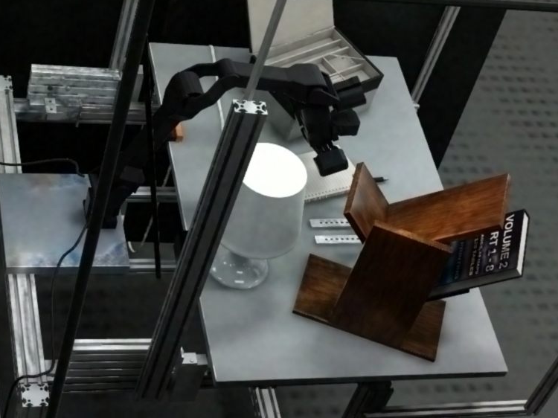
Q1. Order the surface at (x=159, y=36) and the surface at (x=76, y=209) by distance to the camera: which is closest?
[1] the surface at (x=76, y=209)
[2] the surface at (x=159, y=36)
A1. 1

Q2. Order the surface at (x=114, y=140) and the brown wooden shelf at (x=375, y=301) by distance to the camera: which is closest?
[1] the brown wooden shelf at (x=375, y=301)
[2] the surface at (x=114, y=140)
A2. 2

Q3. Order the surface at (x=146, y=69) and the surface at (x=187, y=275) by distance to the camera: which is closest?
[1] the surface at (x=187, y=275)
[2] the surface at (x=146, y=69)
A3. 2

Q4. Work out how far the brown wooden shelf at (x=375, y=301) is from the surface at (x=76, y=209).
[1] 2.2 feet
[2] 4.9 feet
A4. 1

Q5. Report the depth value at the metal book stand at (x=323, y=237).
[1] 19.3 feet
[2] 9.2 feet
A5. 2

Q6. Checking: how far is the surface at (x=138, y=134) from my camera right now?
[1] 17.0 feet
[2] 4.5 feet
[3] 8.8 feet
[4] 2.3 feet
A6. 3

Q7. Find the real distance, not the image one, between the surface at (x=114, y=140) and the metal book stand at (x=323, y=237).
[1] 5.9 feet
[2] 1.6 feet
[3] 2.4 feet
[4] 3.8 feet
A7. 4

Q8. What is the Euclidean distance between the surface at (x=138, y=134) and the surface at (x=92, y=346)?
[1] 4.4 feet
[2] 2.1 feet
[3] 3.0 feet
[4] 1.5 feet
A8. 4

